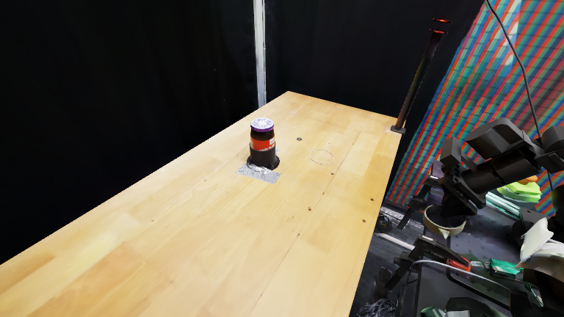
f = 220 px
1. What's the distance to the black round holder located at (264, 161) from the camera position? In centimeters, please. No need to be exact. Number only.
64
2. What's the 3D distance the black round holder located at (264, 161) to the dark jar located at (255, 139)? In centimeters, please. No need to be exact. Number only.
7
3. please estimate depth for the dark jar located at (255, 139)
In centimeters, please. No need to be exact. Number only.
60
4. How far is point (532, 244) from point (45, 231)? In centimeters, please. No need to be exact. Number only.
116
5. Depth estimate for point (413, 274), please. In centimeters, please. No need to be exact. Number only.
127
6. How much distance separates the camera from point (291, 304)? In centimeters, please. No need to be exact. Number only.
37
7. Tell me the distance between the camera and point (532, 244). In centimeters, please. No need to be exact. Number only.
30
